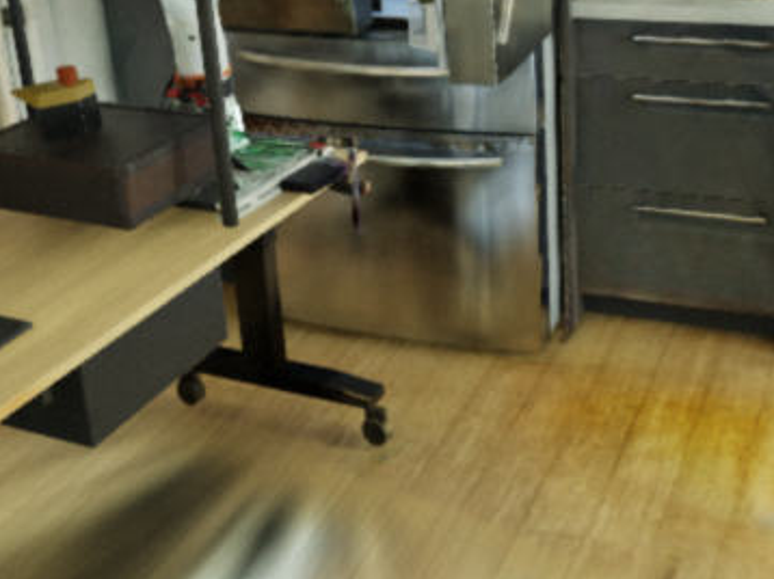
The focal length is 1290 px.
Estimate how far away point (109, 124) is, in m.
2.567
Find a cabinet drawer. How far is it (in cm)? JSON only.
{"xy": [615, 152], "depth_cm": 333.0}
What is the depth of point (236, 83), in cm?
345.0
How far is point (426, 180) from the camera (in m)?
3.297
